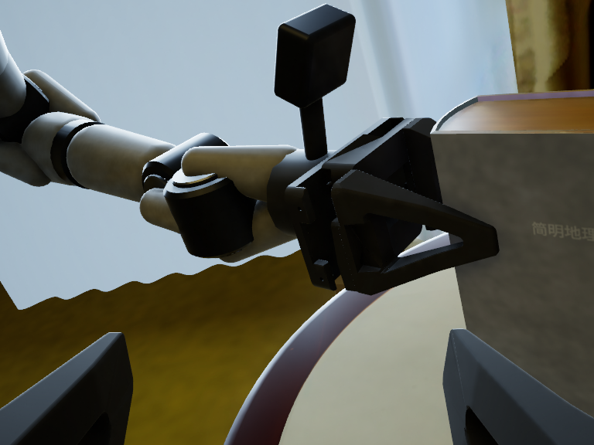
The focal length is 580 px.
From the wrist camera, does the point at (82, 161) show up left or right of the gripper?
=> Left.
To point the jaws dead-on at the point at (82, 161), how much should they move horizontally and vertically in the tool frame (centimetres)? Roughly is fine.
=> Left 18 cm / down 13 cm.
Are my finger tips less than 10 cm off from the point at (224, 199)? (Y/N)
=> N.
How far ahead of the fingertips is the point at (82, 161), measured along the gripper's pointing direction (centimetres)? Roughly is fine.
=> 38 cm.
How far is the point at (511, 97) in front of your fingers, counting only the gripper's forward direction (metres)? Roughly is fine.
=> 0.18 m.
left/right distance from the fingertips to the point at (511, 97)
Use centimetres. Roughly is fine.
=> Right 10 cm.
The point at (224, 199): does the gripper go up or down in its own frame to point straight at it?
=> Down.
